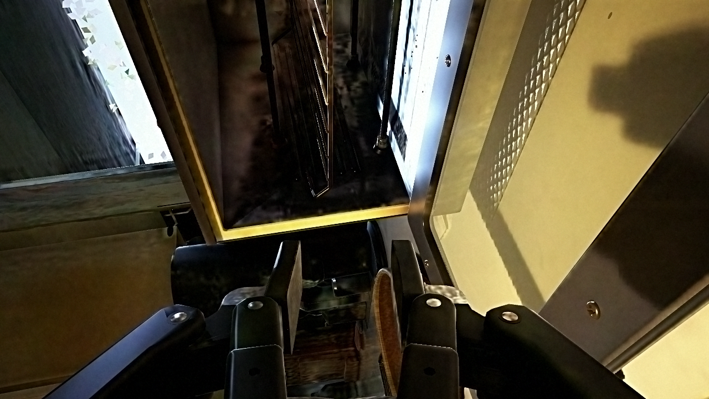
sensor-to-surface at (1, 301) distance - 37.0 in
the surface at (144, 271) distance from viewpoint - 39.0 in
camera depth of the surface at (416, 160) - 15.0 in
